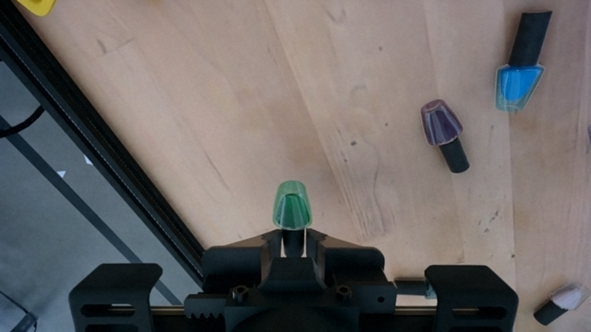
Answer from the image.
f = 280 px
The estimated depth of the bright blue nail polish at 508,91 from the camera is 19.2 centimetres.
Comparing the pale lavender nail polish at 564,295 with the green nail polish at 298,212, the nearer to the camera is the green nail polish.
The image puts the dark purple nail polish at 438,111 at a depth of 19.9 centimetres.
Going straight from the point at 349,259 to the green nail polish at 298,212 covers 4.8 centimetres.
Relative to the camera, the point at 369,235 sits at a depth of 28.4 centimetres.
The point at 349,259 is at a depth of 13.6 centimetres.
Between the point at 288,231 and the point at 251,147, the one that comes first in depth is the point at 288,231.
The depth of the point at 358,3 is 18.3 centimetres.
